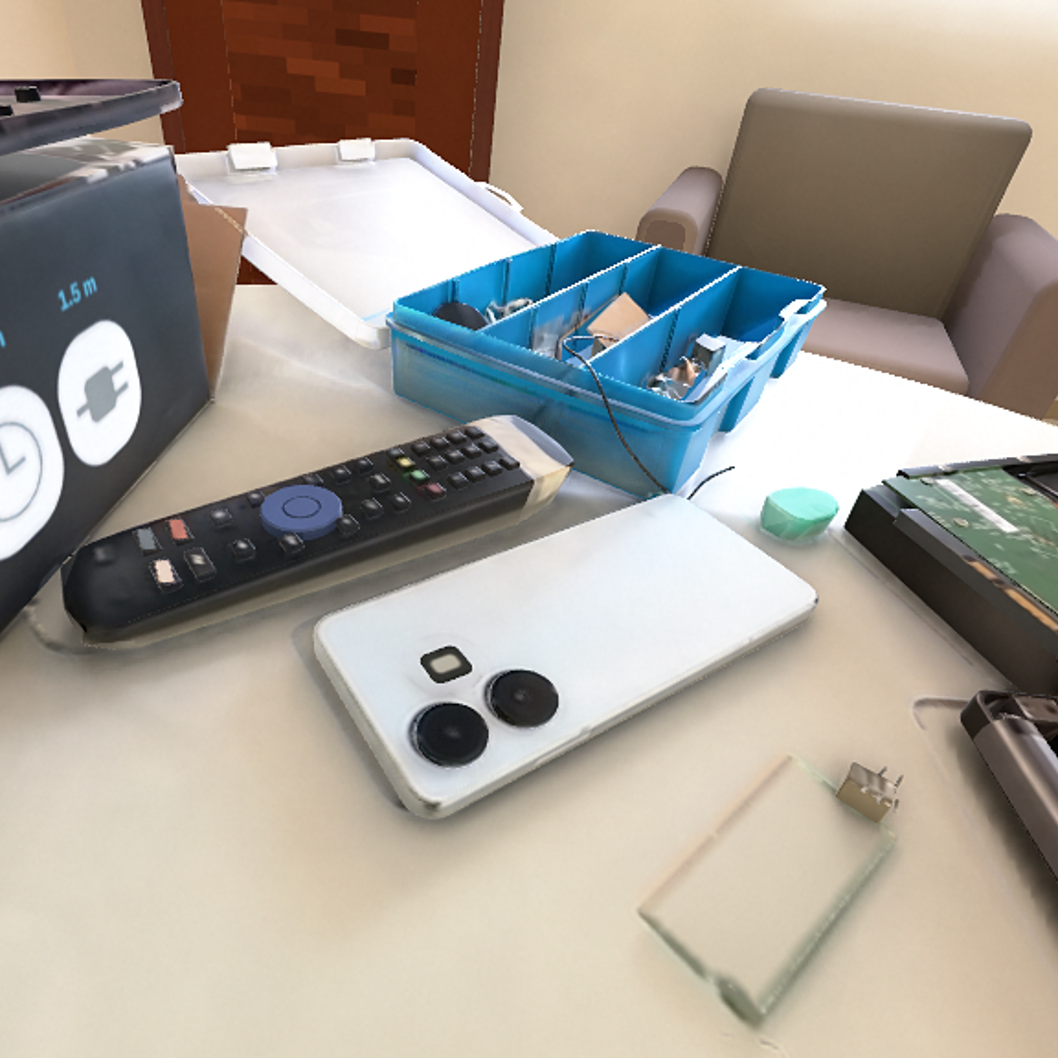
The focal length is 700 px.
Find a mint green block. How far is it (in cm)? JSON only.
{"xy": [801, 518], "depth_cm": 27.9}
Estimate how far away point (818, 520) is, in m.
0.28
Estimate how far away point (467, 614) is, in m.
0.22
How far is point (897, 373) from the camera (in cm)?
150.9
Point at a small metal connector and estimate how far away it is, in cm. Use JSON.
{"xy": [866, 788], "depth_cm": 18.5}
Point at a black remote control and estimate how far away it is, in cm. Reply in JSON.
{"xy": [168, 568], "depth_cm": 21.2}
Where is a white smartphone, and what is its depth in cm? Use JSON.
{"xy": [572, 641], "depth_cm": 21.9}
